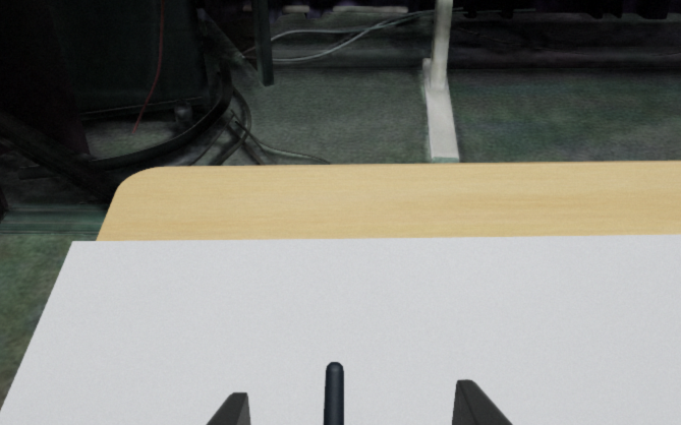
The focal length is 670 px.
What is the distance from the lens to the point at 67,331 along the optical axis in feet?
1.015

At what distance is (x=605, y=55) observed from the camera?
187.4cm

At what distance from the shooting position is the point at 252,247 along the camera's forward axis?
0.355 meters

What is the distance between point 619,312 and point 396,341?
0.107 meters

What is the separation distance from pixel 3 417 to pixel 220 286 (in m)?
0.108

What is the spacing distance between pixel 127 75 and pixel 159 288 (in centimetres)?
131.7

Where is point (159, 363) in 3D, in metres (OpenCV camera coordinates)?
(-0.079, 0.066, 0.295)

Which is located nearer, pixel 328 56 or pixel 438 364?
pixel 438 364

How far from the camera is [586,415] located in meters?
0.272

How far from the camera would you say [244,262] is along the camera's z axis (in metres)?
0.345

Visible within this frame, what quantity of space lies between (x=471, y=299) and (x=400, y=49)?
1.679 metres

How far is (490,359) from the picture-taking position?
0.295 meters

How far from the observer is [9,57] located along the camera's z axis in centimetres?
142.5

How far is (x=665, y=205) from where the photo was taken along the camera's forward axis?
0.412 m

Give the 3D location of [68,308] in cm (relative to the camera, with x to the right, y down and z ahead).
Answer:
(-13.0, 4.6, 32.1)

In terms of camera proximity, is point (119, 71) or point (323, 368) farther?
point (119, 71)

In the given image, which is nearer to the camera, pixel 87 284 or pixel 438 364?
pixel 438 364
